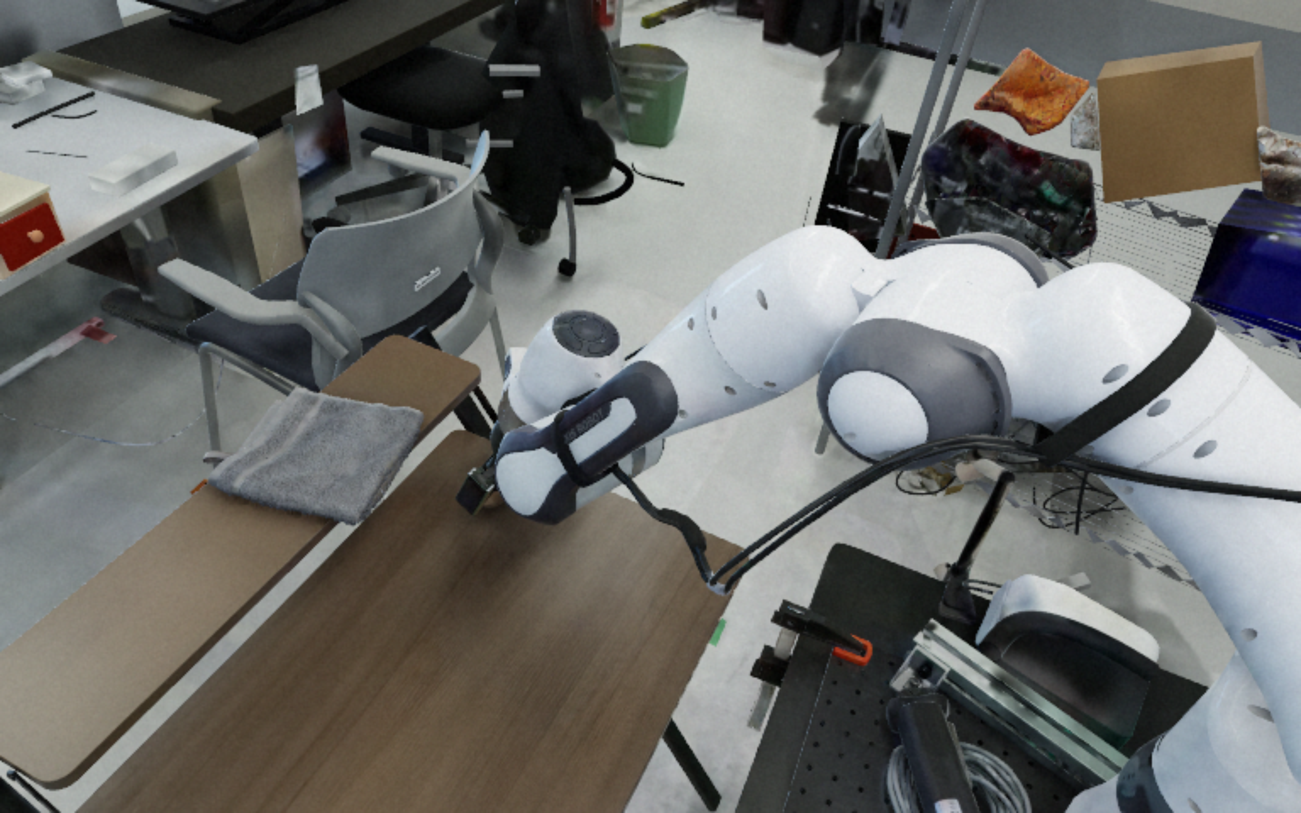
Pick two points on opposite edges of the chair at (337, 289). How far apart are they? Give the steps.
Real size ≈ 63.0 cm
Endpoints: (186, 326), (502, 250)
Apparent size = √((502 − 186)² + (326 − 250)²) = 325 px
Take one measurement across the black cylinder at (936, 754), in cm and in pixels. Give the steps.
Real size ≈ 5.0 cm
Endpoints: (908, 763), (960, 748)
Apparent size = √((960 − 908)² + (763 − 748)²) = 54 px
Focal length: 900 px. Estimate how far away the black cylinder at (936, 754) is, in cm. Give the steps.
Depth = focal length × real size ÷ apparent size = 900 × 5.0 ÷ 54 = 83.3 cm
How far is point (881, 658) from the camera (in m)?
0.959
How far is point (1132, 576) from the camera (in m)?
2.136
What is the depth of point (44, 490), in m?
2.000
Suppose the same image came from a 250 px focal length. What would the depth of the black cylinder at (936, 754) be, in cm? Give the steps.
Depth = focal length × real size ÷ apparent size = 250 × 5.0 ÷ 54 = 23.1 cm
